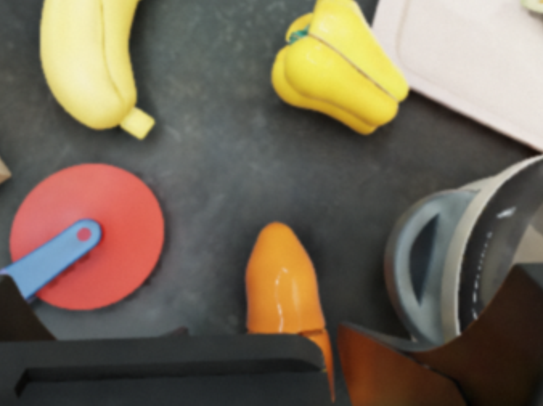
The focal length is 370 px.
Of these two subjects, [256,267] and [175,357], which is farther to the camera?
[256,267]

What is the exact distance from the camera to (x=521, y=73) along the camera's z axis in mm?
192

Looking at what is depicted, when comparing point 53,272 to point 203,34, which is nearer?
point 53,272

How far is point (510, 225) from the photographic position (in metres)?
0.12

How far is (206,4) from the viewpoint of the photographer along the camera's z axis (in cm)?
17.8

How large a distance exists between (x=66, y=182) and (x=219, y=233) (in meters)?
0.07

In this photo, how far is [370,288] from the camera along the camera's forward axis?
0.18 metres

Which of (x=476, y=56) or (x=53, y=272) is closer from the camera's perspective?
(x=53, y=272)

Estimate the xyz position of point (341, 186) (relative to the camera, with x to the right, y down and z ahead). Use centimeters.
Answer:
(3.5, -1.0, 18.1)

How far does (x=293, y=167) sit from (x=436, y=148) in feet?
0.25

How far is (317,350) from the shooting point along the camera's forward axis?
4.2cm

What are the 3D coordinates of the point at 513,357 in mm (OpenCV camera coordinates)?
(35, 22, 56)

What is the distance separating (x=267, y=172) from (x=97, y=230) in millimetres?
76

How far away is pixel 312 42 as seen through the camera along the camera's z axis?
0.13 metres

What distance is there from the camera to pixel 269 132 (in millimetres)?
178

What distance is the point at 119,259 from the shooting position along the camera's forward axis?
16.0 cm

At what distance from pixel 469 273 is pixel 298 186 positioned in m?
0.08
